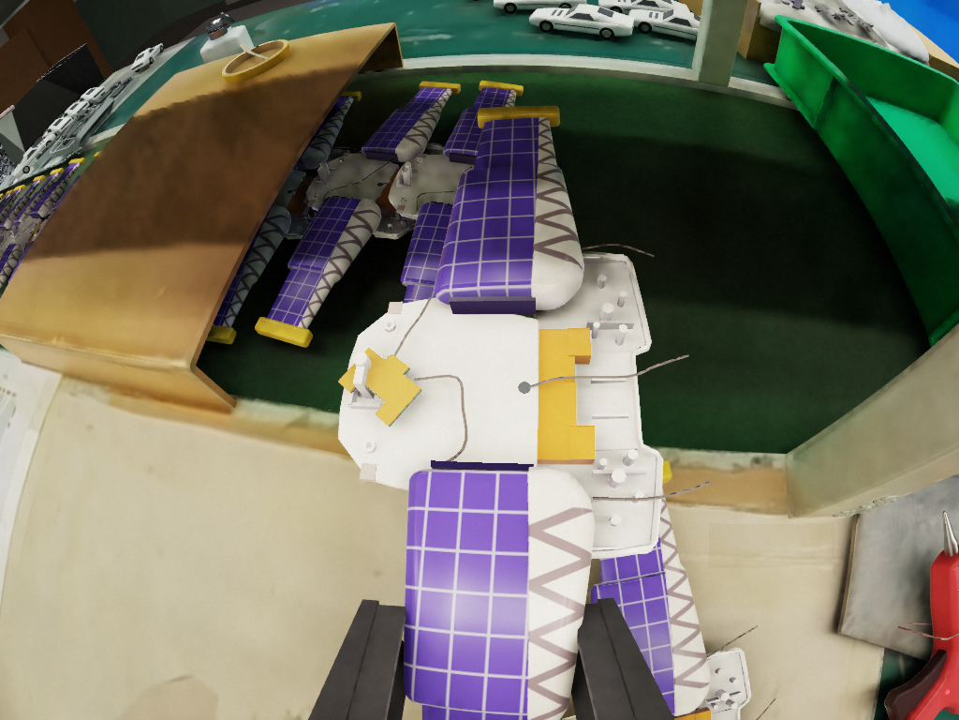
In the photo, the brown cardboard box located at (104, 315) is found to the left of the gripper.
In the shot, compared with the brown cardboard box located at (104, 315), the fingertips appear lower.
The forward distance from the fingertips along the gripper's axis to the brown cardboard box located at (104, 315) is 15.6 centimetres.
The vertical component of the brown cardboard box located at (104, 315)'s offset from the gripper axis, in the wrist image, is 7.7 centimetres up.
